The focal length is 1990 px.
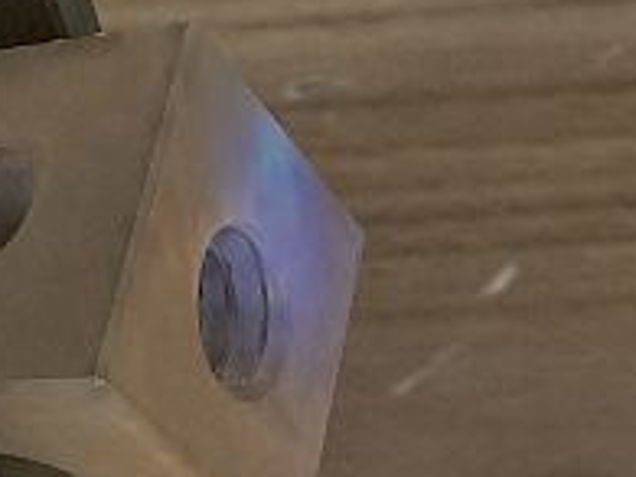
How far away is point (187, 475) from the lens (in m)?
0.137

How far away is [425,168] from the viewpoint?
0.246m

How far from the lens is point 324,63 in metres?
0.254

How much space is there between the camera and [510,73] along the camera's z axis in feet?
0.836

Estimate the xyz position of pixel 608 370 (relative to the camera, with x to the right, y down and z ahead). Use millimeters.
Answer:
(33, 15, 233)

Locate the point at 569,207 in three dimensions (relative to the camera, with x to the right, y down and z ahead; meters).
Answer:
(0.030, -0.004, 0.244)

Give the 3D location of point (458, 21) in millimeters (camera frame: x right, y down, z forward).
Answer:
(18, -28, 259)

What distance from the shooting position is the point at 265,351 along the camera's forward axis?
0.148 meters

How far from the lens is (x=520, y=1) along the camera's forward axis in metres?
0.261

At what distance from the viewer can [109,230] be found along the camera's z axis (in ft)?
0.438

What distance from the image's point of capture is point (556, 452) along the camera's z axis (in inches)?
8.92

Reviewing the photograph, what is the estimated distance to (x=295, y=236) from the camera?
0.498 feet
